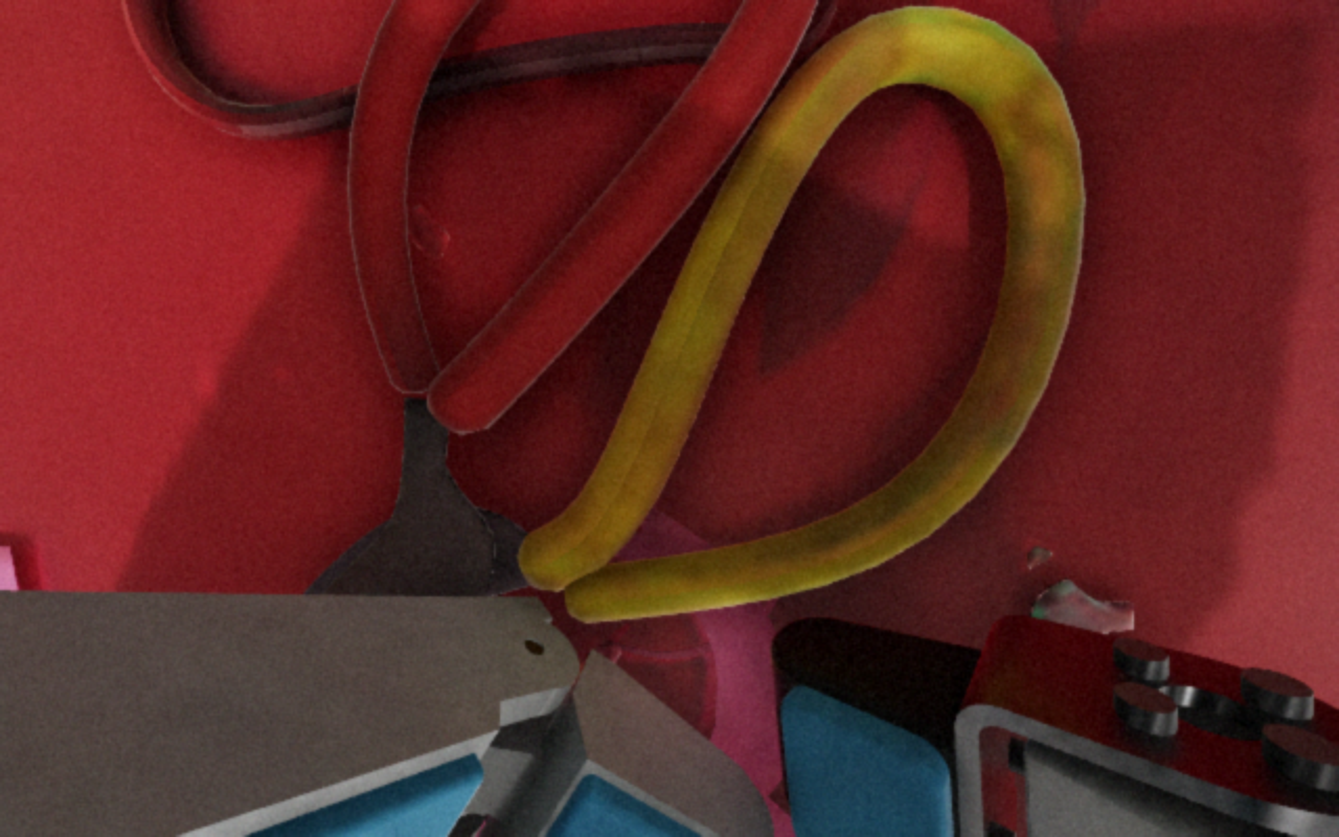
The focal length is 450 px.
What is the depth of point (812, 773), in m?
0.054
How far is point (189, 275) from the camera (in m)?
0.078
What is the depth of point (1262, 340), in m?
0.067
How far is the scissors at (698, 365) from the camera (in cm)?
6.0
